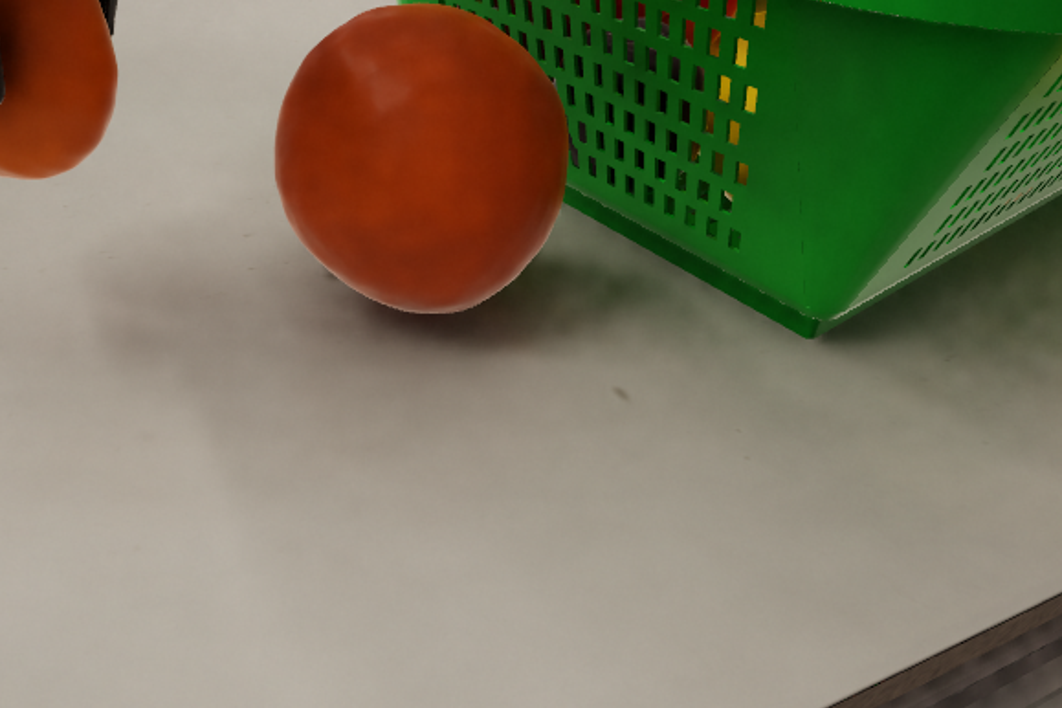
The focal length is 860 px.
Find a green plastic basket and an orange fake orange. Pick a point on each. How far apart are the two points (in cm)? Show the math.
Green plastic basket: at (1018, 50), depth ≈ 17.5 cm
Orange fake orange: at (442, 120), depth ≈ 18.5 cm
Gap in the image plane ≈ 11.8 cm
Depth gap = 18.5 − 17.5 = 1.0 cm
Distance = √(gap in the image plane² + depth gap²) = √(11.8² + 1.0²) = 11.8 cm
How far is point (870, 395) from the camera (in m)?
0.221
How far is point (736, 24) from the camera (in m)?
0.195
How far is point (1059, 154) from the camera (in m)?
0.259
